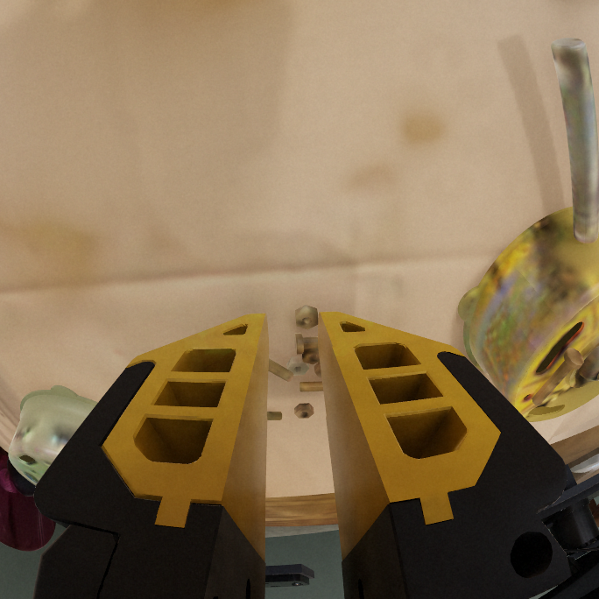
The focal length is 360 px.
Question: Can you tell how far the surface at (170, 304) is from the camera (inches)?
Answer: 4.2 in

Question: So how far away from us is the surface at (200, 301) in this picture (inches)?
Answer: 4.2 in

Question: Report the depth value at the surface at (379, 229). Use inches.
Answer: 3.7 in

